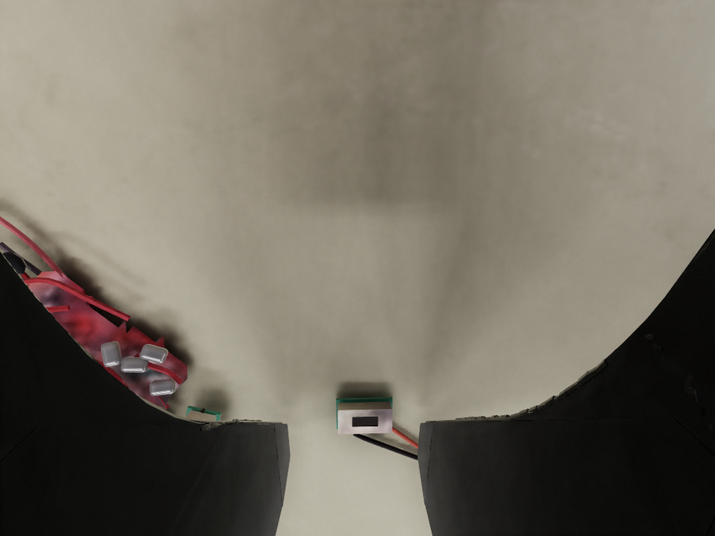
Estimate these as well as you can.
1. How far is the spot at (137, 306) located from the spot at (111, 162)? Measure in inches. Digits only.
1.5
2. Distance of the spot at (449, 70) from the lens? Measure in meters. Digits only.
0.100
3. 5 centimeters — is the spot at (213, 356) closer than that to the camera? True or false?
False
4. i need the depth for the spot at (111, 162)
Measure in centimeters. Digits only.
10.5
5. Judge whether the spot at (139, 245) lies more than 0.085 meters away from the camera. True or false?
True
